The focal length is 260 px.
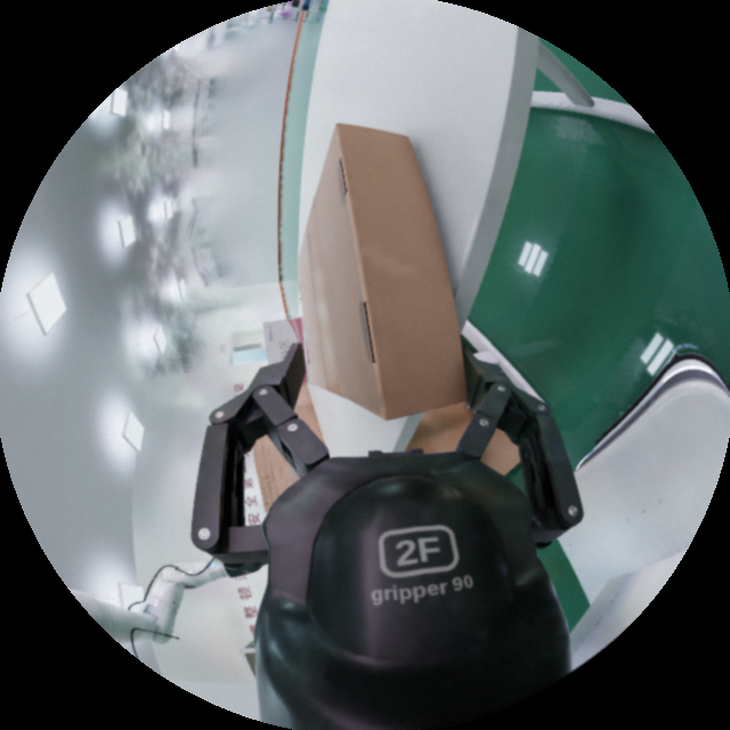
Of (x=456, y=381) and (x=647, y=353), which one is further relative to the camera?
(x=647, y=353)

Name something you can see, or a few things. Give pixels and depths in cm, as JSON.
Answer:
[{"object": "small cardboard box", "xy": [400, 342], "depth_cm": 11.7}]

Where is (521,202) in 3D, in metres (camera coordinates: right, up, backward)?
(0.491, 0.509, -0.583)

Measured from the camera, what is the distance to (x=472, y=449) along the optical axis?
0.08 metres

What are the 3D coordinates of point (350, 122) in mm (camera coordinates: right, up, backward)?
(-16, 280, -202)

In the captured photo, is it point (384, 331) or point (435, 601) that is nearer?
point (435, 601)

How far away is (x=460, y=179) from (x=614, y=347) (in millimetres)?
662

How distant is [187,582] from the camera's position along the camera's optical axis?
415mm

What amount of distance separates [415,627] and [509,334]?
2.945 ft

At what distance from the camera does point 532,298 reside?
65.5 cm

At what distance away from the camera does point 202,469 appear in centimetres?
6.9

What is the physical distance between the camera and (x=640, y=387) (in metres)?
0.36

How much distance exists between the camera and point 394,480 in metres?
0.06

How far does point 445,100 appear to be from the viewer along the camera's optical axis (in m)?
0.09

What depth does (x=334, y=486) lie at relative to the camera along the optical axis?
65mm

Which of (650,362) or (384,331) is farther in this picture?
(650,362)

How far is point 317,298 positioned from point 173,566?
2.725 ft

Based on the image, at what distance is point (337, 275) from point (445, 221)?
0.240ft
